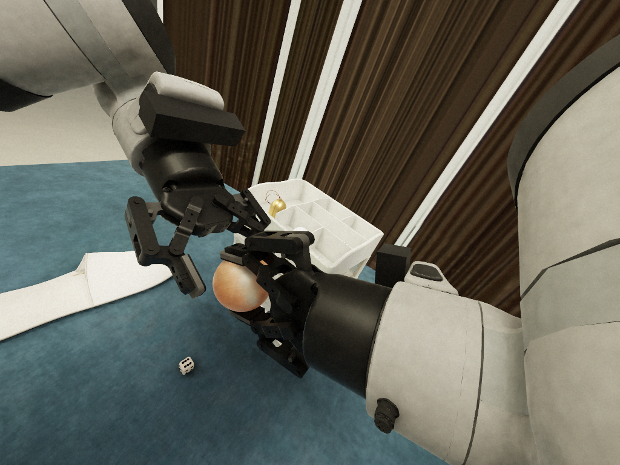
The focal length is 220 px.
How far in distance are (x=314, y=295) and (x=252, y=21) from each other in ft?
3.841

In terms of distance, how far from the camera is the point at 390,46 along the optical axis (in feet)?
2.529

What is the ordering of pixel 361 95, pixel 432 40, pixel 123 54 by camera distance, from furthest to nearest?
pixel 361 95
pixel 432 40
pixel 123 54

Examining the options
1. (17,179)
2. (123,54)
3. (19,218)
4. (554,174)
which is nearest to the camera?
(554,174)

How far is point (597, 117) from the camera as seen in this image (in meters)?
0.071

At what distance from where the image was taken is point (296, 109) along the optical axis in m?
1.037

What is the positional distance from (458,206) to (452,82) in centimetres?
39.1

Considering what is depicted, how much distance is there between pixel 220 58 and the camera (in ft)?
2.951

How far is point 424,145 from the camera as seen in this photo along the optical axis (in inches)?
29.98

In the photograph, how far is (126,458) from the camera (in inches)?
9.40

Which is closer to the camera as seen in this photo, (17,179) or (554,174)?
(554,174)

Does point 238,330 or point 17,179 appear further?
point 17,179

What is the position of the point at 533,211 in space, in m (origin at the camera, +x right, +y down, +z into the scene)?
(0.084, -0.008, 0.081)

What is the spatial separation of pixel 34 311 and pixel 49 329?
3.7 cm

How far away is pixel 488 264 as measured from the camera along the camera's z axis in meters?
0.655

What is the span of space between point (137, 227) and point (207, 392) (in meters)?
0.265

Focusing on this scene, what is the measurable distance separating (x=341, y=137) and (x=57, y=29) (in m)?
0.906

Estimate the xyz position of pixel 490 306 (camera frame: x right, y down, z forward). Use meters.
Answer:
(0.102, 0.042, 0.123)

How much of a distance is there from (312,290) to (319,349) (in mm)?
41

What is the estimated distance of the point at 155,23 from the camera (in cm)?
19.8

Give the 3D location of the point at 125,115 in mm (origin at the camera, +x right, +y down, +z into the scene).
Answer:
(-189, -120, 221)

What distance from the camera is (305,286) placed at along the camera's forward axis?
16.7 cm

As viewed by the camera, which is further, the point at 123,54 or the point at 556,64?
the point at 556,64
